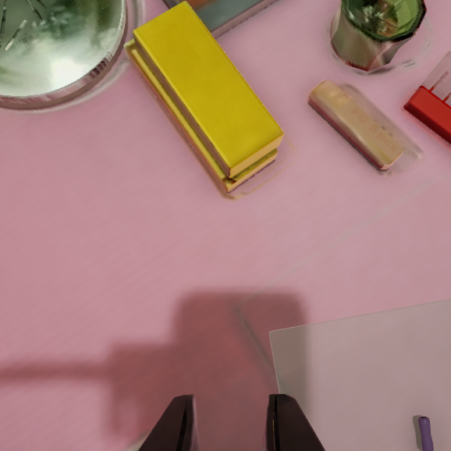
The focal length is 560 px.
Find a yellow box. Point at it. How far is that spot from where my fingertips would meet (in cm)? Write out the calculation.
Where the fingertips would meet: at (228, 431), depth ≈ 9.0 cm
Yellow box: at (229, 108), depth ≈ 18.8 cm
Forward = object depth - fingertip depth = 18.8 - 9.0 = 9.8 cm
Right of the fingertips ≈ -0.5 cm
Down from the fingertips ≈ -6.0 cm
Straight-line distance = √(forward² + right² + down²) = √(9.8² + (-0.5)² + (-6.0)²) = 11.5 cm
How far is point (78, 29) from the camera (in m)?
0.215
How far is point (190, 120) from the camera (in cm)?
19.4
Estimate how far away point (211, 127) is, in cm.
18.6
